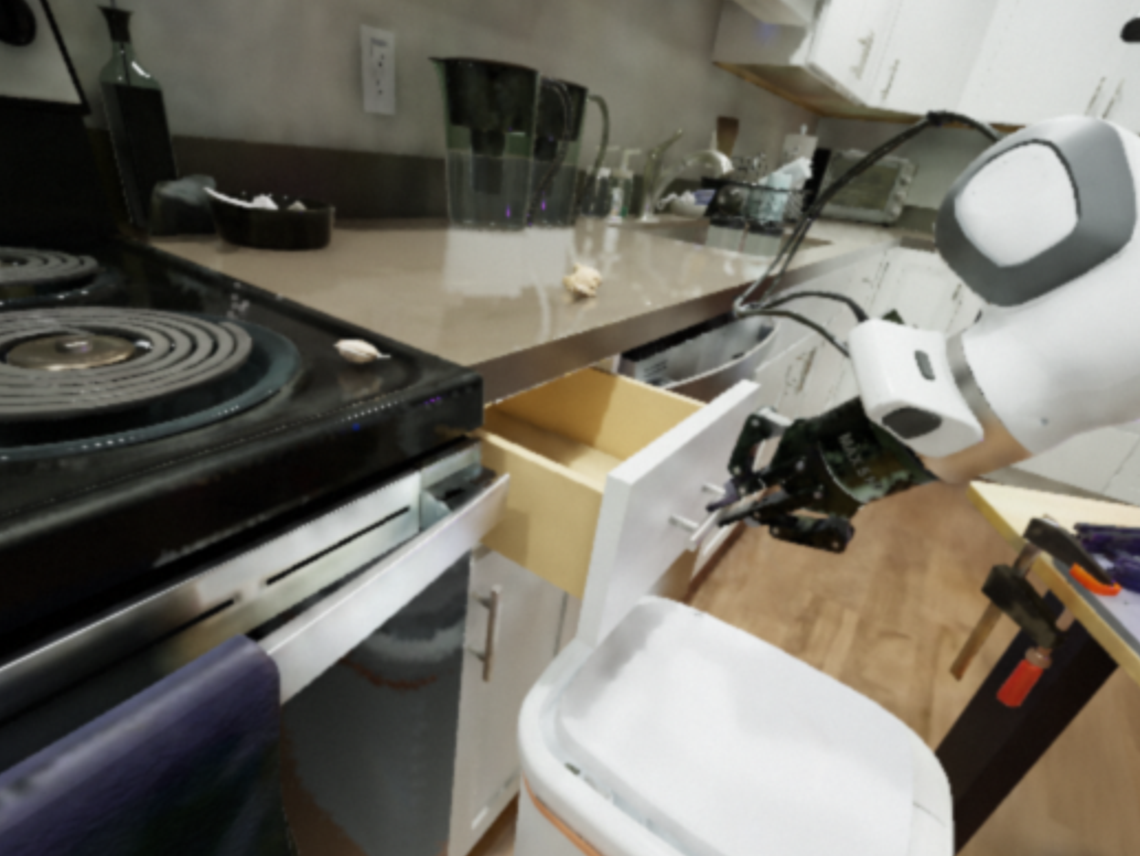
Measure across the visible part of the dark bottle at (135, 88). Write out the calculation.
Physical size ~ 6.8 cm
Edge pixels: (101, 97), (160, 83)
Apparent size = sqrt((160 - 101)**2 + (97 - 83)**2) = 61 px
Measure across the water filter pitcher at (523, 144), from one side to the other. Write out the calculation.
Physical size ~ 22.7 cm
Edge pixels: (445, 144), (568, 144)
Apparent size = 568 - 445 = 123 px
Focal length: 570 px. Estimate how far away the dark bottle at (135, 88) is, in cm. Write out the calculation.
Depth = focal length * physical size / apparent size = 570 * 6.8 / 61 = 63.5 cm
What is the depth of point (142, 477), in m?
0.247
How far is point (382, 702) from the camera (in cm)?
45.9
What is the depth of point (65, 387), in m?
0.296
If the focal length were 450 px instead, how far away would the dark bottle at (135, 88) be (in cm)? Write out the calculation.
Depth = focal length * physical size / apparent size = 450 * 6.8 / 61 = 50.2 cm
